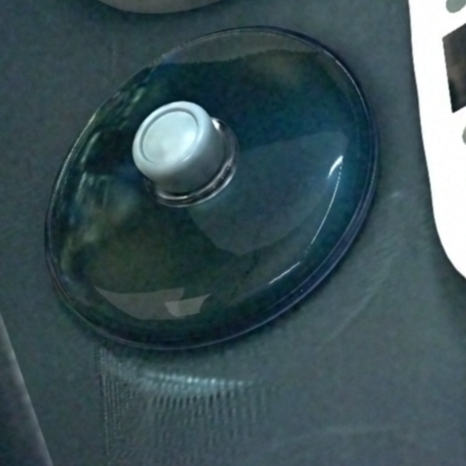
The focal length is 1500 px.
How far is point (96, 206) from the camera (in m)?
0.47
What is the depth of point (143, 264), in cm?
45.0
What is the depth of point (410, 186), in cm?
44.1
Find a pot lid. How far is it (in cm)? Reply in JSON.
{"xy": [278, 132], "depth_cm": 45.3}
